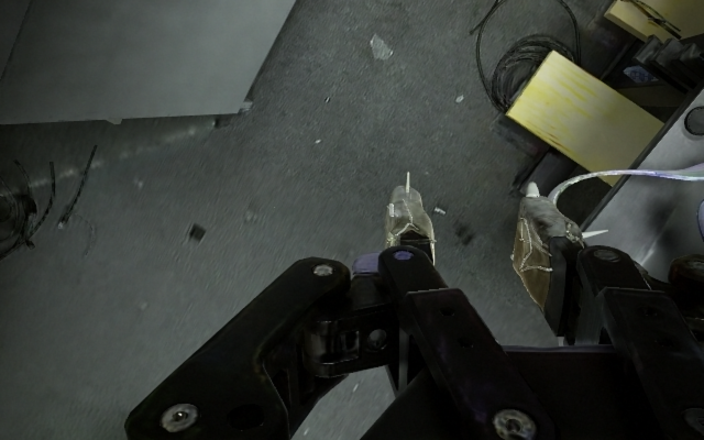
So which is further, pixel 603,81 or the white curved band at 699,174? pixel 603,81
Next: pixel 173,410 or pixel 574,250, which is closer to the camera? pixel 173,410
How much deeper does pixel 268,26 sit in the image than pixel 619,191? approximately 568 mm
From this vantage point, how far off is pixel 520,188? approximately 1064 mm
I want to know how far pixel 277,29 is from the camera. approximately 1041 mm
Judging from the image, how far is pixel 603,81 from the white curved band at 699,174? approximately 700 mm
